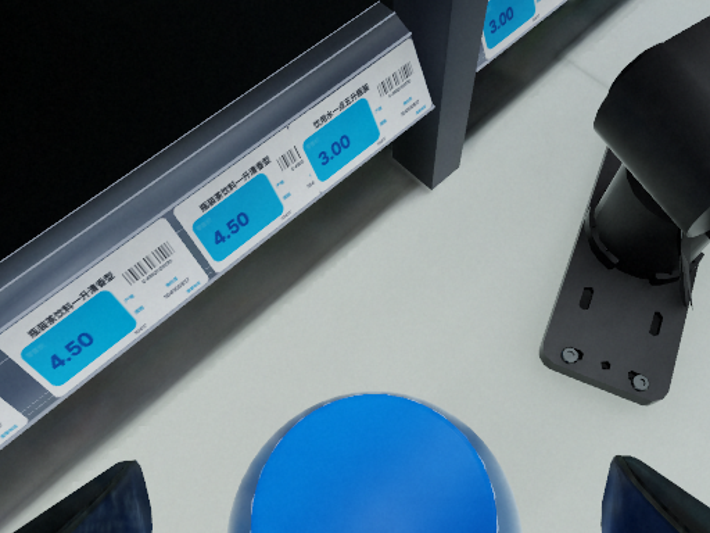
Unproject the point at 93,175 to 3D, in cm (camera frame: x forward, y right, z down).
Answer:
(29.3, -11.9, -4.1)

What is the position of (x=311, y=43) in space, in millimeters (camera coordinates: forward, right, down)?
(326, -22, -114)

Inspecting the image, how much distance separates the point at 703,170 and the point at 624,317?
0.122 m

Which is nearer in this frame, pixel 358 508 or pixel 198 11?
pixel 358 508

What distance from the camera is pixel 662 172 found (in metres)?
0.260

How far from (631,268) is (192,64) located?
26.2 cm

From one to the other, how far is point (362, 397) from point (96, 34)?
0.968 ft

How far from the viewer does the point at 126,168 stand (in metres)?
0.294

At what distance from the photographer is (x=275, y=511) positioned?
0.103m

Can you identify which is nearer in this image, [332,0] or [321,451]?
[321,451]

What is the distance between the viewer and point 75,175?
29.3cm

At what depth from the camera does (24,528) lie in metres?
0.078

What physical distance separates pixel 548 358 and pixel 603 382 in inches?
1.23

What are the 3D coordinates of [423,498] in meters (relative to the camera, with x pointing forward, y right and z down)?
(0.103, 0.011, 0.039)

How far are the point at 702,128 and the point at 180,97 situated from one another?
23.4 centimetres

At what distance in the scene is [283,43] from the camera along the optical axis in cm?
32.6

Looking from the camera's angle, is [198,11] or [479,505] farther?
[198,11]

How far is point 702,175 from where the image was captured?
0.246m

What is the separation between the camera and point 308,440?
10.8 cm

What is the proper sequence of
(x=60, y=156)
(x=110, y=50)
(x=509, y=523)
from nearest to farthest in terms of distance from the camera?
(x=509, y=523) → (x=60, y=156) → (x=110, y=50)

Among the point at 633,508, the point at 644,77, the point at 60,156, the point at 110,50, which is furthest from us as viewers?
the point at 110,50

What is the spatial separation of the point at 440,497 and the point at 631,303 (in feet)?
0.937

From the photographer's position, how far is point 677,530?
73 millimetres
